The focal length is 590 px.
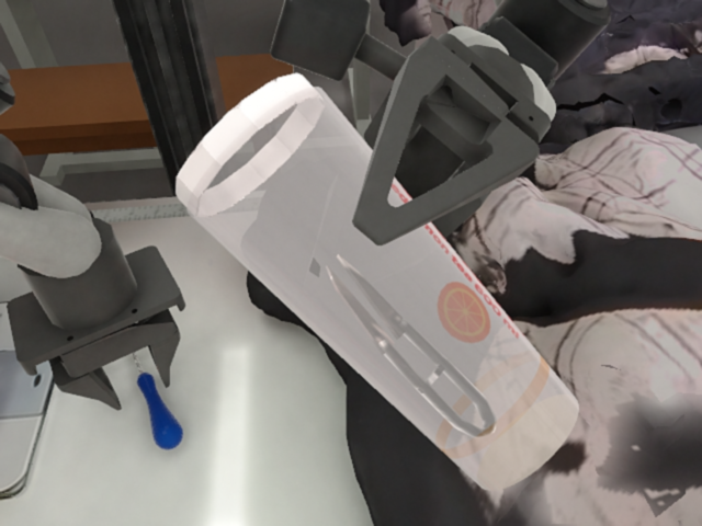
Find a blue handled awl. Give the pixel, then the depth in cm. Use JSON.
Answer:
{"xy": [170, 427], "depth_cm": 42.8}

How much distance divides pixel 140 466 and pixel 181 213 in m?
0.268

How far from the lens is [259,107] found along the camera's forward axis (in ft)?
0.752

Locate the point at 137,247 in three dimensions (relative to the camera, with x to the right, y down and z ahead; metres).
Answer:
(-0.208, -0.016, 0.579)

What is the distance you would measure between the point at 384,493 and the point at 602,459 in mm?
131

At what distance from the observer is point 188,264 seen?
56.2cm

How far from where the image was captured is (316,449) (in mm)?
437

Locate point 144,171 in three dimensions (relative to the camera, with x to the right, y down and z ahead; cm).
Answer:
(-63.7, -28.2, 183.0)

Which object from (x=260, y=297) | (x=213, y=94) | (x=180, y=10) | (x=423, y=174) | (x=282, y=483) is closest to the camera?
(x=423, y=174)

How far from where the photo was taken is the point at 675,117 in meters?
0.692

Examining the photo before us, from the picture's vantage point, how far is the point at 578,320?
34.1cm

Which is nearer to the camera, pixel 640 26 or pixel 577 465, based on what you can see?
pixel 577 465

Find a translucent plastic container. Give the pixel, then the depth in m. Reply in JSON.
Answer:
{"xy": [274, 166], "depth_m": 0.225}

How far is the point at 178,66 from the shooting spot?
0.825 m

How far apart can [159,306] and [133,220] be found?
10.06 inches

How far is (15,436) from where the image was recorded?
44.8 cm

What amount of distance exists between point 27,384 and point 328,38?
37.2 cm

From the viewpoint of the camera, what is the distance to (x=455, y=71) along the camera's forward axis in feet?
0.800

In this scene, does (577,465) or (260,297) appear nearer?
(577,465)
